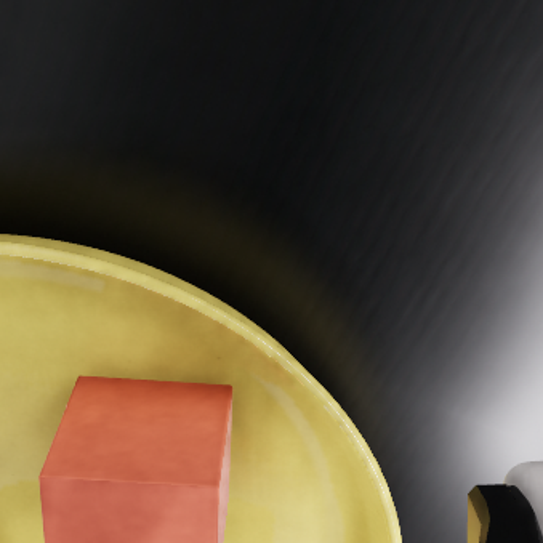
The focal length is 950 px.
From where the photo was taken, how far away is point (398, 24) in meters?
0.185

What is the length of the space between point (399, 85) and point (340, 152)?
0.72 inches

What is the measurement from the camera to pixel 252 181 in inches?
7.90

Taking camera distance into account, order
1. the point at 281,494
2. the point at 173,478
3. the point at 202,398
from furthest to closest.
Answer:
the point at 281,494 > the point at 202,398 > the point at 173,478

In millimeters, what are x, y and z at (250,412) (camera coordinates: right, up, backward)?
(-5, -33, -223)

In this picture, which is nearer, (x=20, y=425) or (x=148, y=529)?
(x=148, y=529)

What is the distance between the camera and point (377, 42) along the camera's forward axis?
0.186 meters

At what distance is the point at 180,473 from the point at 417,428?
0.068 meters

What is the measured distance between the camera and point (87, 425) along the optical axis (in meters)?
0.202

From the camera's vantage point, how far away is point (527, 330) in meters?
0.217

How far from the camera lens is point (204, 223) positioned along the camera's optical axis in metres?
0.206

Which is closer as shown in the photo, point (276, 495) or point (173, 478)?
point (173, 478)

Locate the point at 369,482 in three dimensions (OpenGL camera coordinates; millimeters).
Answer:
(23, -49, -219)

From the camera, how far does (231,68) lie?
0.189 meters

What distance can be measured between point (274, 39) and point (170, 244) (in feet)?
0.165

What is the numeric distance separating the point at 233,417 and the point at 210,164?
62 mm

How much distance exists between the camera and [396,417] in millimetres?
230

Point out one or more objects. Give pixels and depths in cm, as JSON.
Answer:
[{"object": "red-orange cube", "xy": [101, 481], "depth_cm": 18.7}]
